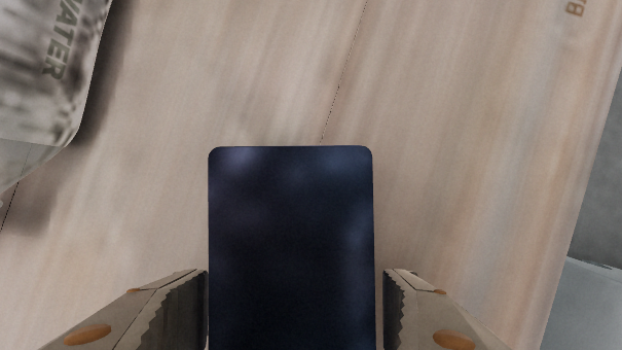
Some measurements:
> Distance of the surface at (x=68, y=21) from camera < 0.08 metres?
No
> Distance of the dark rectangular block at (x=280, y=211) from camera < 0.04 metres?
No
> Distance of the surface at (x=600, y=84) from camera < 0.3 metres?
Yes
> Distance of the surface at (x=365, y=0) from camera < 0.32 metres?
Yes
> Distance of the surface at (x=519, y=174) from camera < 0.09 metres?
No
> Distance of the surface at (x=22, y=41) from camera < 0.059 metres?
No
